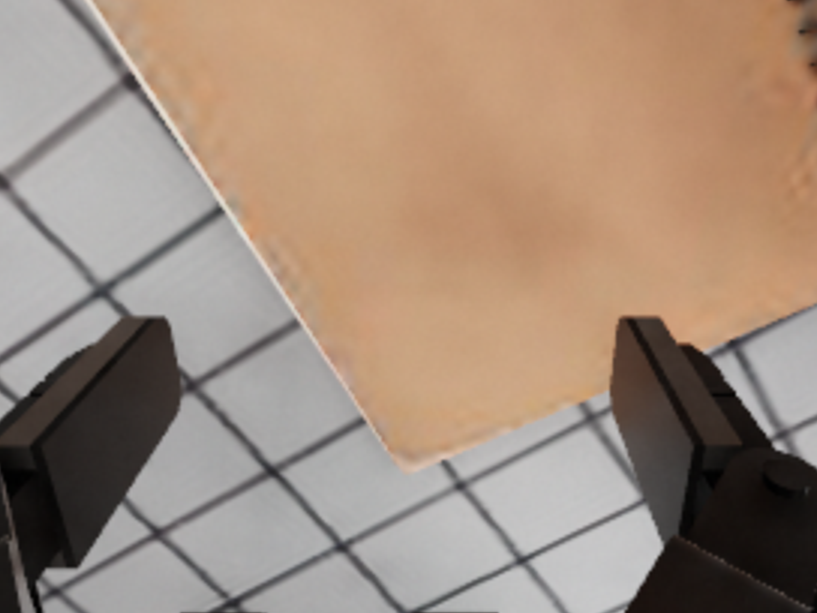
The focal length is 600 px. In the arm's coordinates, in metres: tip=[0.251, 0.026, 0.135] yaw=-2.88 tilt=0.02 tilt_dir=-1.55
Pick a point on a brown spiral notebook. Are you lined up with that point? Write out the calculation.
Brown spiral notebook: pixel (509, 82)
Going straight down, the gripper lands at: (408, 266)
Gap right in the image ≈ 0.025 m
Gap up in the image ≈ 0.047 m
Image right, in the arm's axes = (cos(yaw), sin(yaw)) = (cos(-2.88), sin(-2.88)) = (-0.966, -0.259)
Image up, in the arm's axes = (-sin(yaw), cos(yaw)) = (0.259, -0.966)
Move = gap right · image right + gap up · image up = 0.025 · (-0.966, -0.259) + 0.047 · (0.259, -0.966) = (-0.012, -0.052) m
New position = tip + move = (0.251, 0.026) + (-0.012, -0.052) = (0.239, -0.026) m
Distance to move = √((-0.012)² + (-0.052)²) = 0.053 m
Lined up (within 0.02 m)? 0.053 ≥ 0.02, so no
